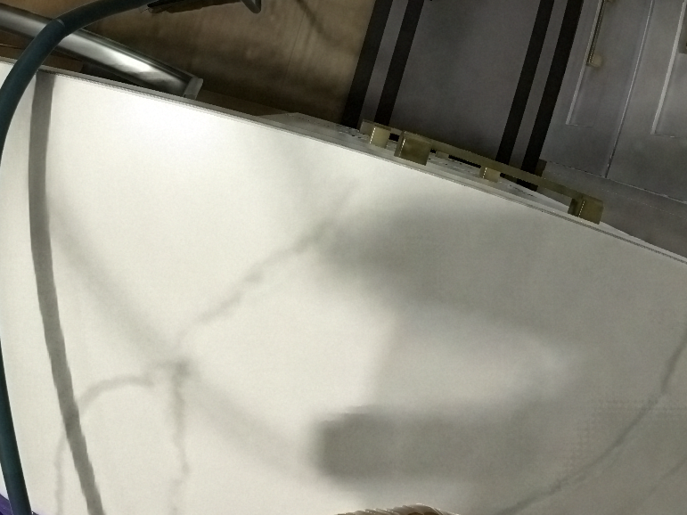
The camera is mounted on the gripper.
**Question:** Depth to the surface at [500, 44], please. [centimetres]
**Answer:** That's 99.8 cm.

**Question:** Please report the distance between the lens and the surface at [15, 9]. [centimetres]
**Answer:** 23.4 cm.

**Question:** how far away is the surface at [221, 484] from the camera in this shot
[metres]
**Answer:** Roughly 0.204 m from the viewpoint.

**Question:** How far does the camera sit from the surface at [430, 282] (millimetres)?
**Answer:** Looks like 180 mm.

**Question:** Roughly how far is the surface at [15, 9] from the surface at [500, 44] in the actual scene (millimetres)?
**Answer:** It's about 975 mm.

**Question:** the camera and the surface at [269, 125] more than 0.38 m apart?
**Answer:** no

